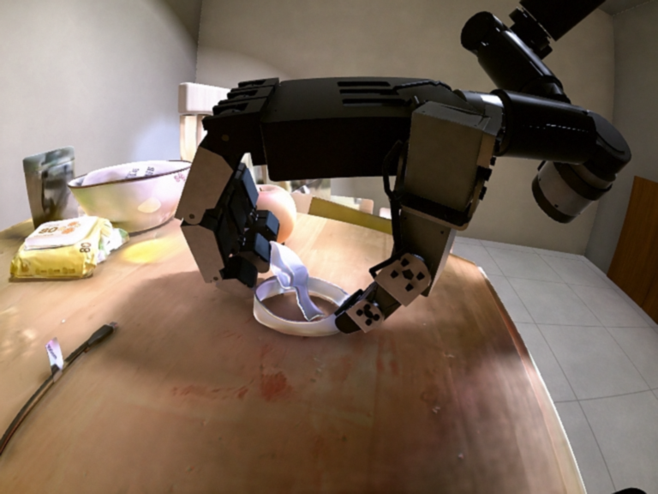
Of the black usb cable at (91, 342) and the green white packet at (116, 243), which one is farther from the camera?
The green white packet, it's more distant.
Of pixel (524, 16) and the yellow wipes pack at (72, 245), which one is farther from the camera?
Pixel (524, 16), it's more distant.
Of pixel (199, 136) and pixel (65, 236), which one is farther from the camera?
Pixel (199, 136), it's more distant.
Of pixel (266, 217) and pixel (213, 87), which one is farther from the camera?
Pixel (213, 87), it's more distant.
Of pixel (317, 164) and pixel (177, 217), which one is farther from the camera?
Pixel (177, 217), it's more distant.
